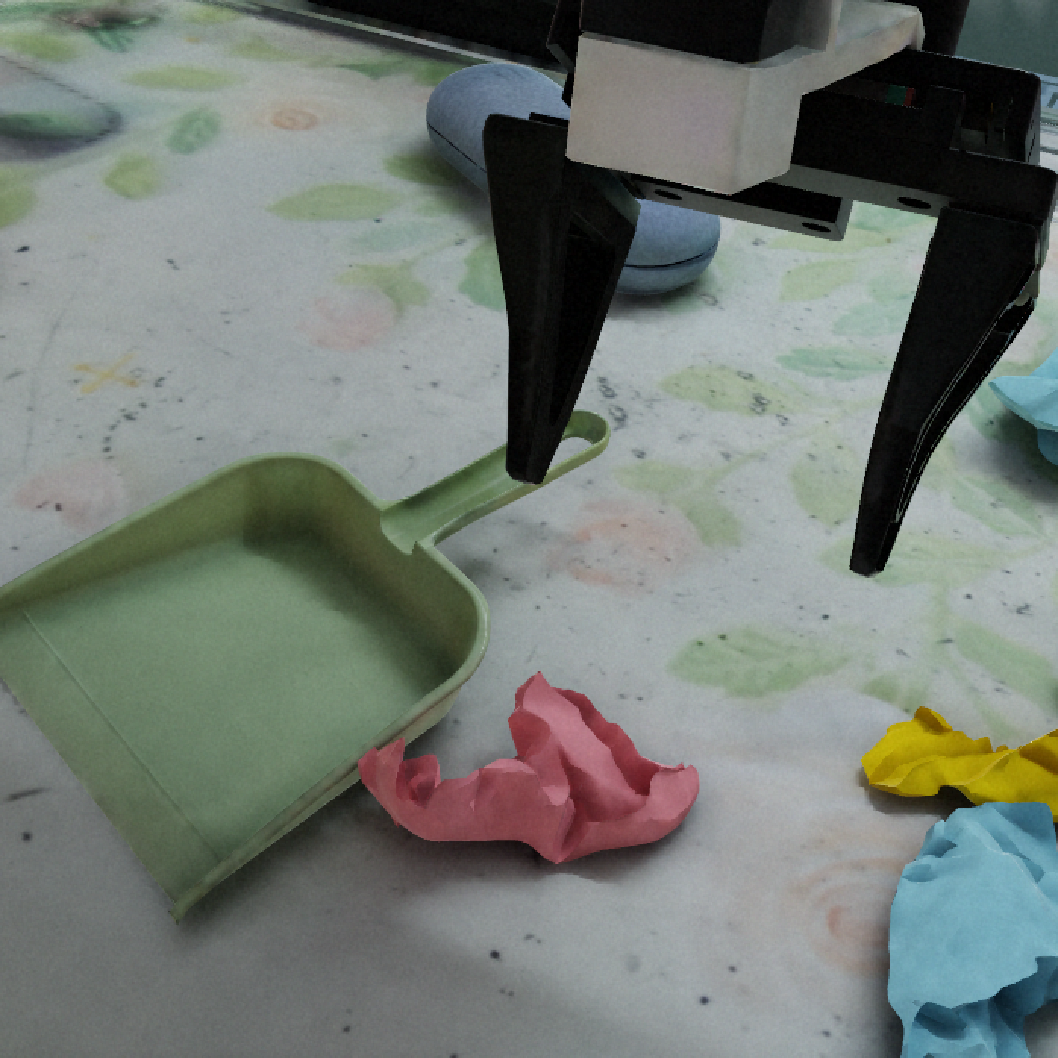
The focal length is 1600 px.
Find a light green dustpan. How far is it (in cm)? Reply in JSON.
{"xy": [273, 569], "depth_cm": 48.7}
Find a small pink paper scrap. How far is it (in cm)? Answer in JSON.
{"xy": [596, 788], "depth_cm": 41.1}
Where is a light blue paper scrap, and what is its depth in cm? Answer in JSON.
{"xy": [1005, 911], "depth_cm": 38.3}
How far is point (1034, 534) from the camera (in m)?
0.525
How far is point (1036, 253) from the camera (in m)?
0.309
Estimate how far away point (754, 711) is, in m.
0.455
